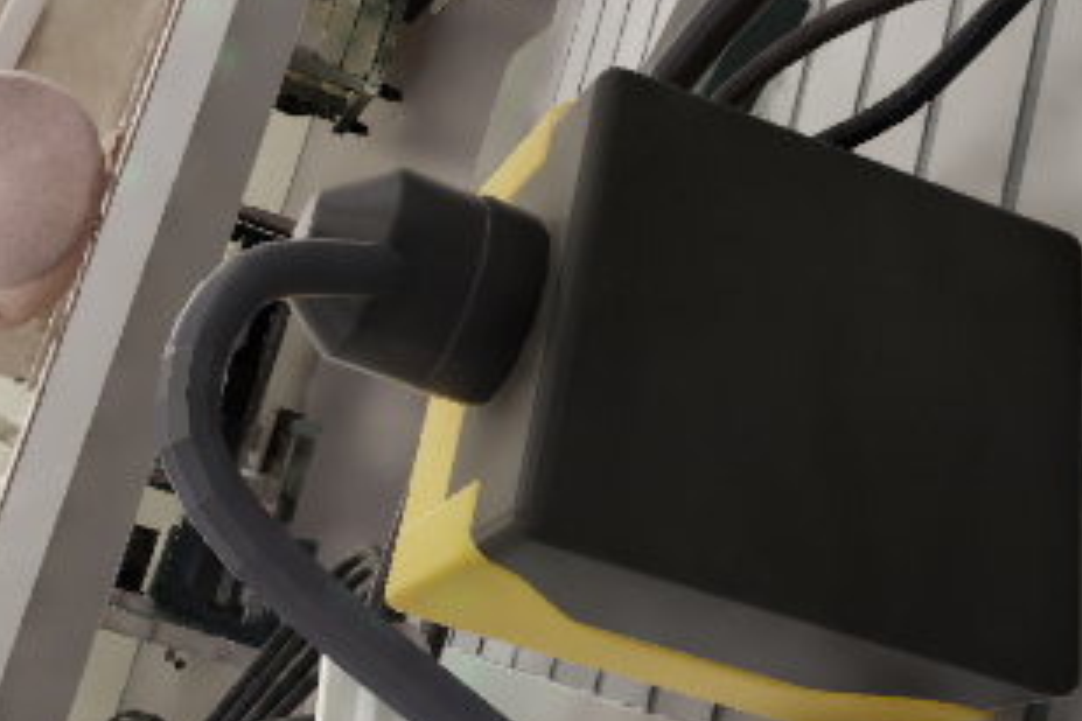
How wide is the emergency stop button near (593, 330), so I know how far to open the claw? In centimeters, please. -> 10.0 centimetres
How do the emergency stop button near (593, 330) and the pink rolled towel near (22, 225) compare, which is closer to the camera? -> the emergency stop button
